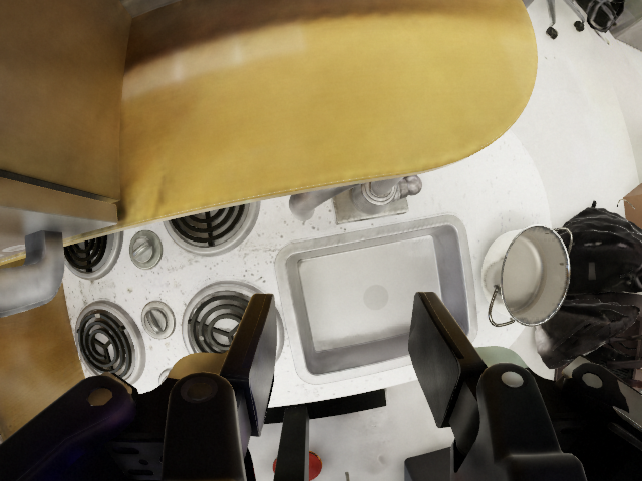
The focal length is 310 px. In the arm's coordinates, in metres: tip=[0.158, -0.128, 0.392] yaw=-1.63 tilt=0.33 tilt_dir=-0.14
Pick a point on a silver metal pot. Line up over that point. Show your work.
Silver metal pot: pixel (540, 287)
Going straight down, the gripper lands at: (319, 264)
Offset right in the image: about 0.326 m
Offset up in the image: about -0.036 m
Image right, in the arm's axes = (cos(yaw), sin(yaw)) = (cos(-1.63), sin(-1.63)) = (-0.059, -0.998)
Image up, in the arm's axes = (-sin(yaw), cos(yaw)) = (0.998, -0.059)
Move = offset right * image right + offset up * image up = 0.326 * (-0.059, -0.998) + (-0.036) * (0.998, -0.059) = (-0.055, -0.323) m
New position = tip + move = (0.158, -0.128) + (-0.055, -0.323) = (0.103, -0.451) m
Length of the move = sqrt((-0.055)^2 + (-0.323)^2) = 0.328 m
Lined up before the move (within 0.02 m)? 0.328 >= 0.02, so no
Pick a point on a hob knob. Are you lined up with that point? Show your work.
Hob knob: pixel (158, 319)
Going straight down, the gripper lands at: (319, 264)
Offset right in the image: about -0.211 m
Offset up in the image: about -0.072 m
Image right, in the arm's axes = (cos(yaw), sin(yaw)) = (cos(-1.63), sin(-1.63)) = (-0.059, -0.998)
Image up, in the arm's axes = (-sin(yaw), cos(yaw)) = (0.998, -0.059)
Move = offset right * image right + offset up * image up = -0.211 * (-0.059, -0.998) + (-0.072) * (0.998, -0.059) = (-0.059, 0.215) m
New position = tip + move = (0.158, -0.128) + (-0.059, 0.215) = (0.099, 0.087) m
Length of the move = sqrt((-0.059)^2 + 0.215^2) = 0.223 m
Lined up (within 0.02 m)? 0.223 >= 0.02, so no
